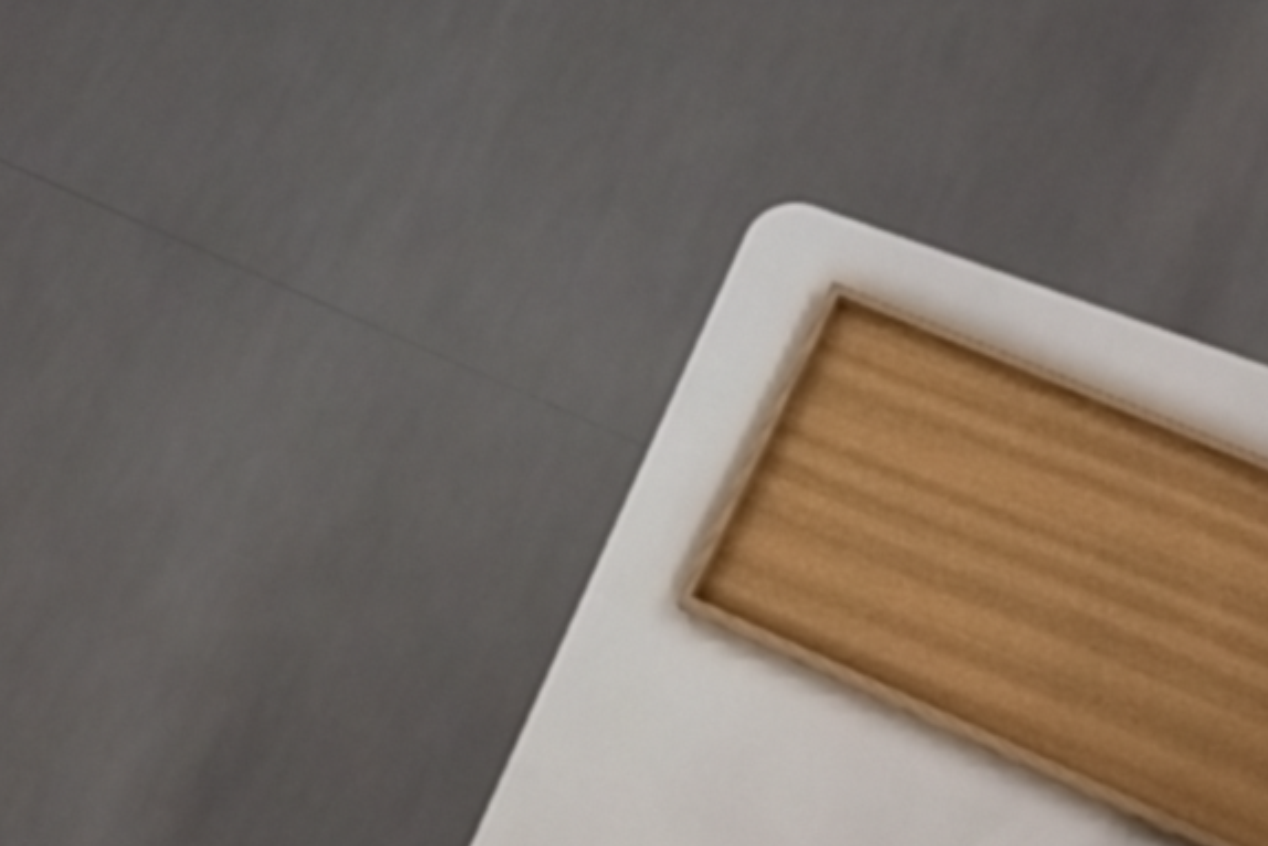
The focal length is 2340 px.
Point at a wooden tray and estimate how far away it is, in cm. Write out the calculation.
Pixel: (725, 511)
Opposite edges: (683, 602), (840, 282)
Size in the image = sqrt((840 - 683)**2 + (602 - 282)**2) = 356 px
Physical size ~ 25.8 cm
Distance from the camera = focal length * physical size / size in the image = 2340 * 25.8 / 356 = 169.6 cm
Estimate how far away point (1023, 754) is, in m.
1.563
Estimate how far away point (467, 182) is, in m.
2.667
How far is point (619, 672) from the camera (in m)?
1.653
